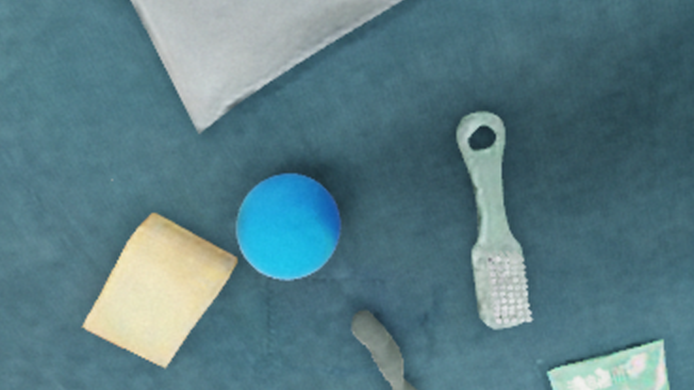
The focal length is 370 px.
- 10 cm wide hole, the yellow block pass or not
A) No B) Yes
- B
- How far do you reckon the mint green brush seen at (496, 311) is from the blue ball seen at (281, 210)?
A) 17.8 cm B) 11.5 cm
- A
- gripper aperture needed for the blue ball?
A) 27.9 cm B) 13.0 cm C) 6.1 cm D) 59.8 cm
- C
